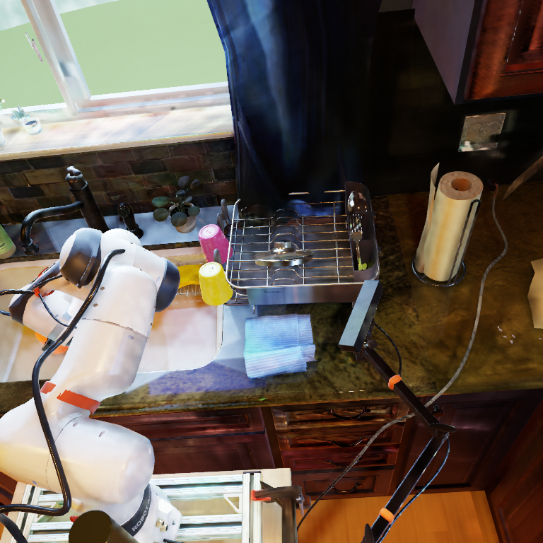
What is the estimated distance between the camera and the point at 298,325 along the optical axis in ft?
4.10

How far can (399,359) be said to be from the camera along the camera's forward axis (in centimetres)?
102.5

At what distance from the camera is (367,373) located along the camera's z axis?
1.15 meters

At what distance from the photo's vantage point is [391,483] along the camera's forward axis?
168.0cm

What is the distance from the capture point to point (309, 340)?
1217 millimetres

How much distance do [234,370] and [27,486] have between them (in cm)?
50.1

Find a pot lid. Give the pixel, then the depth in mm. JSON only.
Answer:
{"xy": [285, 257], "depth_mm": 1221}

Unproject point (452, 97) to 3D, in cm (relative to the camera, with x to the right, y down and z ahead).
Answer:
(32.0, -30.9, 91.9)

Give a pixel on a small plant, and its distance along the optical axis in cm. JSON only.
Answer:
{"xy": [184, 213], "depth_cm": 143.4}

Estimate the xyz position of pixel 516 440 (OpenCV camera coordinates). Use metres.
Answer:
(0.676, 0.465, 1.429)

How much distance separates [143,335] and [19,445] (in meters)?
0.23

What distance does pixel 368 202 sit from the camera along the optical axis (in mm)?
1309

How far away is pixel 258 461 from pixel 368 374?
0.49 m

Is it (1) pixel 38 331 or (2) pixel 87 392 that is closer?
(2) pixel 87 392

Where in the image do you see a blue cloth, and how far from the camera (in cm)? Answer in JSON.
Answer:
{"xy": [281, 334], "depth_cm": 123.3}

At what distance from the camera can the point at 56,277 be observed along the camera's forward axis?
1.01 m

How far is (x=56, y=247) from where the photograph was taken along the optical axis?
1509 millimetres

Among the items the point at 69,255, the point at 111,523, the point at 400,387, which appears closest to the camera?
the point at 111,523

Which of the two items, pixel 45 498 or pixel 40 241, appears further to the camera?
pixel 40 241

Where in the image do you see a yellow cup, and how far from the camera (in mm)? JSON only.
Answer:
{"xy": [215, 285], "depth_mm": 1199}

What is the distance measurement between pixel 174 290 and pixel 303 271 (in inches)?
17.03
